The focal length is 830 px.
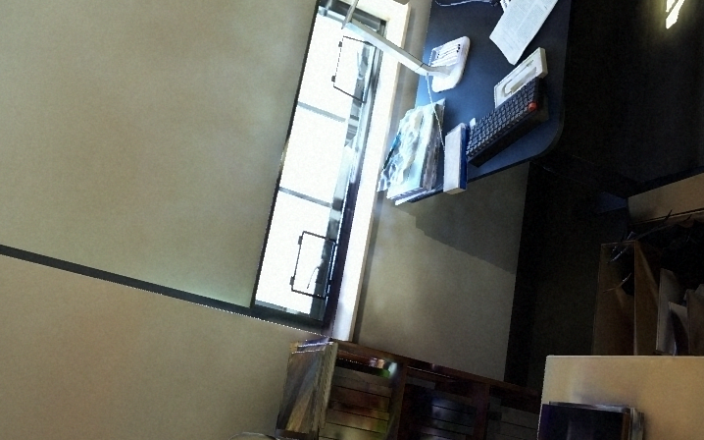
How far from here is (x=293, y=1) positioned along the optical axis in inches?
117.78

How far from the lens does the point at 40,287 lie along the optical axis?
94.31 inches

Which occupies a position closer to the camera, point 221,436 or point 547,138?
point 547,138

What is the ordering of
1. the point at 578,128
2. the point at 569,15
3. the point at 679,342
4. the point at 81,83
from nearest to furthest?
1. the point at 679,342
2. the point at 569,15
3. the point at 81,83
4. the point at 578,128

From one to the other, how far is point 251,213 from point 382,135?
1.873ft

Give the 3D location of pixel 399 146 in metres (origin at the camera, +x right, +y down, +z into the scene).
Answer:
(0.162, -0.250, 2.835)

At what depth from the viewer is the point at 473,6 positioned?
108.69 inches

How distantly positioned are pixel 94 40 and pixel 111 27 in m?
0.073

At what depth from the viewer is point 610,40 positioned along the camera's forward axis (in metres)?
3.240

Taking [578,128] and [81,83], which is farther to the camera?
[578,128]

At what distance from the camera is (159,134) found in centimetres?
268.2

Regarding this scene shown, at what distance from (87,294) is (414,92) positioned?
1391 millimetres

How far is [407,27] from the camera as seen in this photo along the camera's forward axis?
10.293 feet

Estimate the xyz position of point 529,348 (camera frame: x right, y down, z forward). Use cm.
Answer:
(66.9, 48.0, 315.8)

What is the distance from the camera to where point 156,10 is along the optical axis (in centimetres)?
274.1

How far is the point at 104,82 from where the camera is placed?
262.3 centimetres

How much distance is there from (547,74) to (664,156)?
777mm
